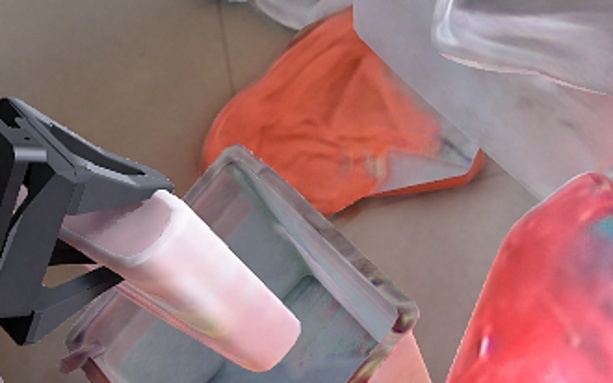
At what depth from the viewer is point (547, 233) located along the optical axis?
2.098ft

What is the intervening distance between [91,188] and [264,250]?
44.1 cm

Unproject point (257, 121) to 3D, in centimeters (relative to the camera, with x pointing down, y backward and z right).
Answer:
(-6.3, -96.8, -4.3)

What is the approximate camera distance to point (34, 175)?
0.429 metres

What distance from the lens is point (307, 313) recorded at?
0.923 metres

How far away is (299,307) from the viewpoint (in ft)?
3.042

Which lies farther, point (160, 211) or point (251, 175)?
point (251, 175)

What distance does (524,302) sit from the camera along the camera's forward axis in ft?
2.032

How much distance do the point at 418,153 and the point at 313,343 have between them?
193mm

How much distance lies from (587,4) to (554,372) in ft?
0.747

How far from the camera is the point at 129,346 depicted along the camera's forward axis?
2.629 feet

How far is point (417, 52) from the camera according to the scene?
830mm

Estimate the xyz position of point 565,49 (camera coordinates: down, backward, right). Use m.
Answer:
(-0.088, -0.631, 0.159)

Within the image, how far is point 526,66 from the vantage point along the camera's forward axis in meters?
0.643

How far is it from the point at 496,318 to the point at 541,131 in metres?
0.171
